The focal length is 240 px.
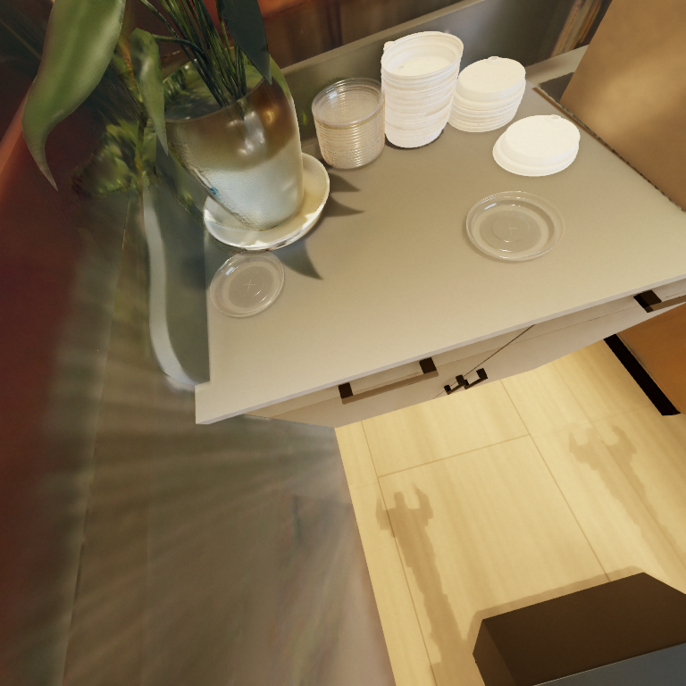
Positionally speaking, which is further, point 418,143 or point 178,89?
point 418,143

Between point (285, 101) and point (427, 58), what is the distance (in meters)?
0.228

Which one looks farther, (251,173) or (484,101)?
(484,101)

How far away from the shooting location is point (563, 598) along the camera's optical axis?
0.688m

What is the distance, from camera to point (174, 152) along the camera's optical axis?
0.726 ft

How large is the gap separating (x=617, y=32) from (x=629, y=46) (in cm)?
2.2

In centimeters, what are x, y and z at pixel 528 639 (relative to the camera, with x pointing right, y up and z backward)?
(47.1, -75.5, -60.5)

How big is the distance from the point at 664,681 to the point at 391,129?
1155mm

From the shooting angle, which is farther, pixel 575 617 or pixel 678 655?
pixel 575 617

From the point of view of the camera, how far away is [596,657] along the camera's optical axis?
1.711 ft

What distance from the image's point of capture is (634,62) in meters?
0.244

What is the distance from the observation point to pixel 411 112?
11.65 inches

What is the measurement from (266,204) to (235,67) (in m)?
0.103

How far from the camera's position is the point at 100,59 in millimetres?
120

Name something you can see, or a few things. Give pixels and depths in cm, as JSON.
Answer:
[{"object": "plant pot", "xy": [212, 119], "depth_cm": 19.5}, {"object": "clear lid", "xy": [522, 233], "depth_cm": 25.6}, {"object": "cabinet", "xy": [578, 331], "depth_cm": 42.9}]

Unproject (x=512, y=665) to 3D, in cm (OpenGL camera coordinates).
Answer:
(39.8, -75.8, -55.9)

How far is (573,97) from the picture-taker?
1.002ft

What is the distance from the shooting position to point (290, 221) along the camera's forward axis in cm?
31.5
